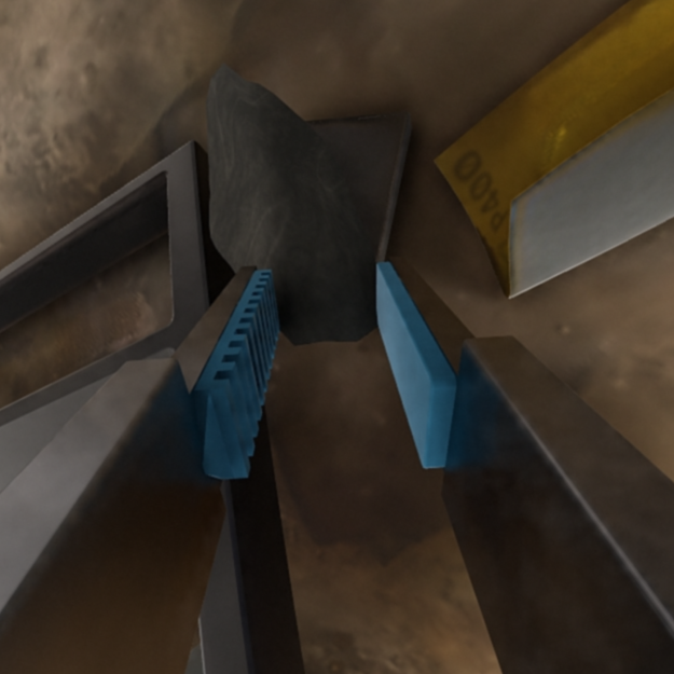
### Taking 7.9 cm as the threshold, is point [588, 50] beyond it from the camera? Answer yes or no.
yes

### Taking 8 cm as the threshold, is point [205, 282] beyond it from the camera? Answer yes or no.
yes

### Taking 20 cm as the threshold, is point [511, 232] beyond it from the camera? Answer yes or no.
no

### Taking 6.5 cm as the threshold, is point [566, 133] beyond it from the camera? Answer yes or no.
yes

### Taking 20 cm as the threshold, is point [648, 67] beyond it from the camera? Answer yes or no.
no

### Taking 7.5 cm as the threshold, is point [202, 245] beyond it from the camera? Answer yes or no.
yes

